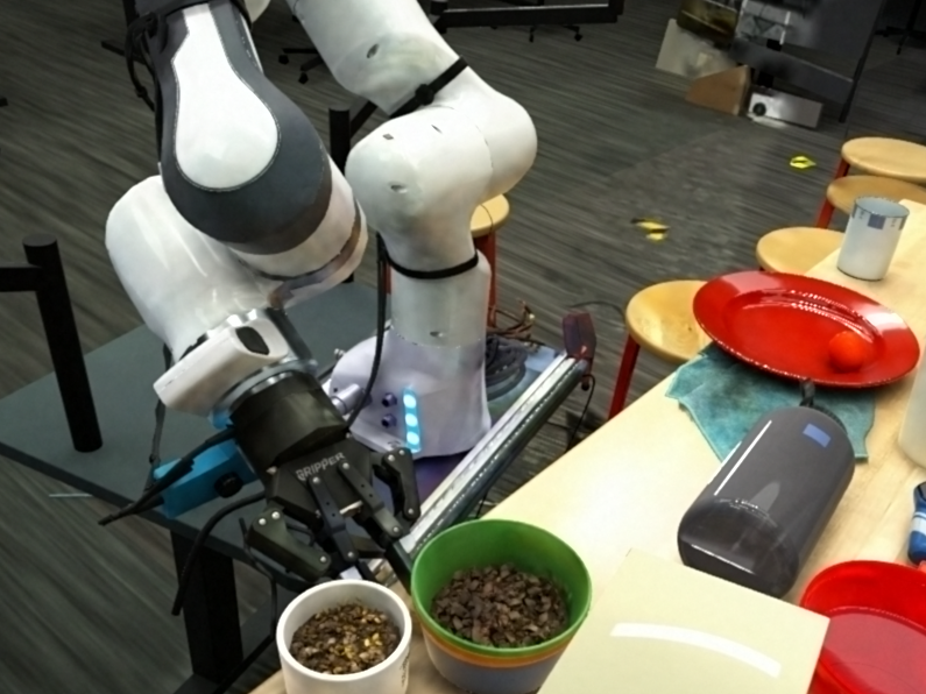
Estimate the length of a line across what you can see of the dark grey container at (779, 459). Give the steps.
Actual size ≈ 9.1 cm
Opposite edges: (718, 470), (825, 528)
Size in pixels = √((825 − 718)² + (528 − 470)²) = 122 px
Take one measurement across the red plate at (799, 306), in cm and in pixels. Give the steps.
Actual size ≈ 25.6 cm
Opposite edges: (693, 300), (918, 357)
Size in pixels = √((918 − 693)² + (357 − 300)²) = 232 px
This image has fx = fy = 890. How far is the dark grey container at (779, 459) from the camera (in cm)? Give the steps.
Distance = focal length × actual size / size in pixels = 890 × 9.1 / 122 = 66.4 cm
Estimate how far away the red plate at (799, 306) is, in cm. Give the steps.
Distance = focal length × actual size / size in pixels = 890 × 25.6 / 232 = 98.2 cm
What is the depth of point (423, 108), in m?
0.915
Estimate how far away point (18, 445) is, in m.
1.000
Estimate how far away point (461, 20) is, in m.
1.430
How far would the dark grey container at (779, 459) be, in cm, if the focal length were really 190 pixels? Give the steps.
Distance = focal length × actual size / size in pixels = 190 × 9.1 / 122 = 14.2 cm
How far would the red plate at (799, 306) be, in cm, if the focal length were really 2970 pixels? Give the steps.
Distance = focal length × actual size / size in pixels = 2970 × 25.6 / 232 = 327.7 cm
